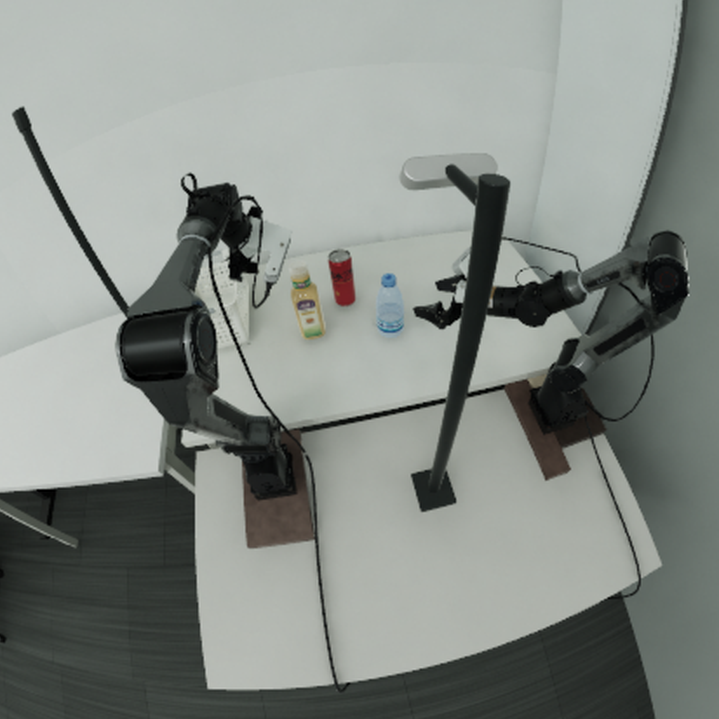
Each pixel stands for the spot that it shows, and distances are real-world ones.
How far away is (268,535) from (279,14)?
1131mm

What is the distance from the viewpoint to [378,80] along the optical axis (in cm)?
76.4

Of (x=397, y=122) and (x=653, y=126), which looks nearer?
(x=653, y=126)

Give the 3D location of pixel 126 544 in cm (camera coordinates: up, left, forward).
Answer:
(-79.4, 102.0, 125.4)

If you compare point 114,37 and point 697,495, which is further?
point 697,495

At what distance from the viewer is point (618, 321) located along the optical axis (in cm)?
49.6

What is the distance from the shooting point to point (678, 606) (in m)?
0.659

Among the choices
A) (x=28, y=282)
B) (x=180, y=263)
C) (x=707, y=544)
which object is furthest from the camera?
(x=28, y=282)

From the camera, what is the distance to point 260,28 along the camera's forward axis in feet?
1.991

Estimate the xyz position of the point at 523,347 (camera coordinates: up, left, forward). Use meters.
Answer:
(0.031, -0.390, 0.828)

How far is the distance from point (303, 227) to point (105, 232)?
0.626m

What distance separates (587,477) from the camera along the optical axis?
643mm

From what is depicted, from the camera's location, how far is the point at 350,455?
2.417 ft

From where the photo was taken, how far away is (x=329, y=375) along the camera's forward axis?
823 millimetres

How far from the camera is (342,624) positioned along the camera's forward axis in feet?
1.716

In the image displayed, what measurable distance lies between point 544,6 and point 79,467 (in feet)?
5.598

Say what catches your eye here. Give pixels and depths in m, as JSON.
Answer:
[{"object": "red soda can", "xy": [342, 293], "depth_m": 0.921}, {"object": "yellow drink bottle", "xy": [312, 321], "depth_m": 0.850}, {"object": "clear water bottle", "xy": [392, 324], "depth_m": 0.836}]

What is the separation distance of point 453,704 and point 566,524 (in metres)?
0.858
